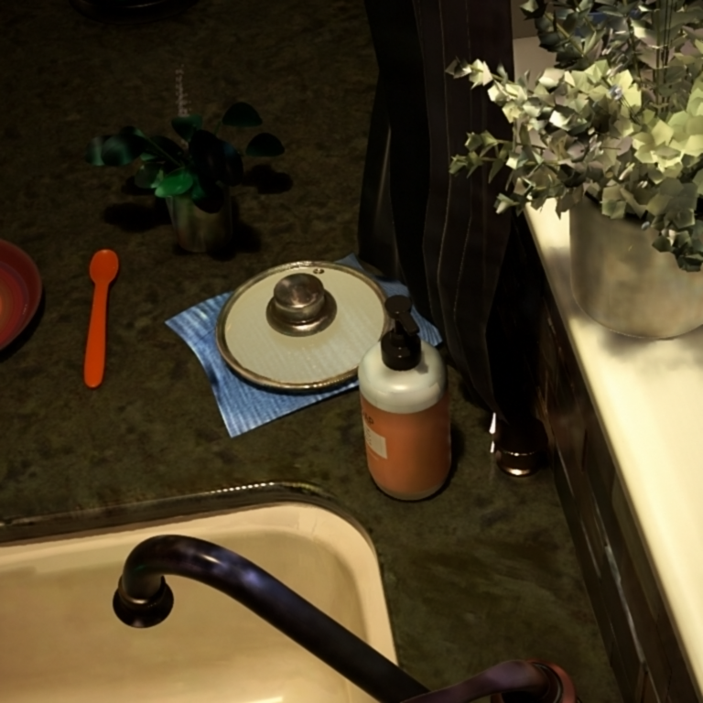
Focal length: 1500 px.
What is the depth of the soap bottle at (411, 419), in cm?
111.6
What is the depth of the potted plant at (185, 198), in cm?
140.7
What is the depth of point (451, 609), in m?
1.087
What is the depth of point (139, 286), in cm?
135.6
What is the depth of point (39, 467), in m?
1.208
